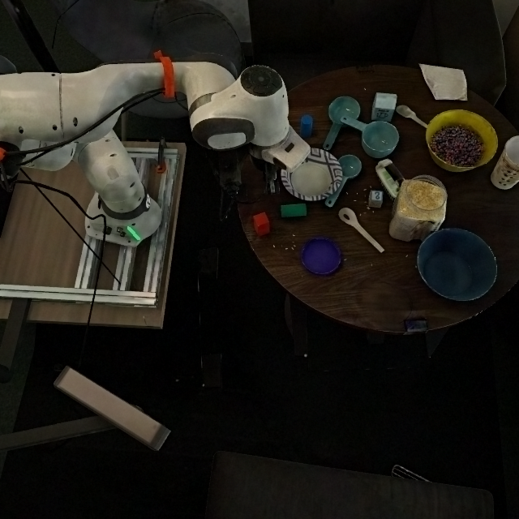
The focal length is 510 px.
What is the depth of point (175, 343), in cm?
223.9
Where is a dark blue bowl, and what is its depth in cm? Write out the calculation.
Position in the image: (448, 257)
Opposite edges: (420, 245), (493, 282)
Apparent size = sqrt((493 - 420)^2 + (282 - 245)^2) = 82 px
True size ≈ 17.4 cm
Depth = focal length * true size / apparent size = 510 * 17.4 / 82 = 108.2 cm
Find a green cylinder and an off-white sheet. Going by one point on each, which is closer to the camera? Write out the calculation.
Green cylinder: at (300, 212), depth ≈ 123.0 cm
Off-white sheet: at (440, 86), depth ≈ 138.9 cm
Compare the depths: 123.0 < 138.9
Answer: green cylinder
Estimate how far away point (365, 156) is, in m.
1.313
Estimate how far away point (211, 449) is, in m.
2.061
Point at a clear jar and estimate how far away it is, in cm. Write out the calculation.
Position in the image: (412, 199)
Opposite edges: (392, 205), (445, 211)
Apparent size = sqrt((445 - 392)^2 + (211 - 205)^2) = 53 px
True size ≈ 12.8 cm
Depth = focal length * true size / apparent size = 510 * 12.8 / 53 = 123.2 cm
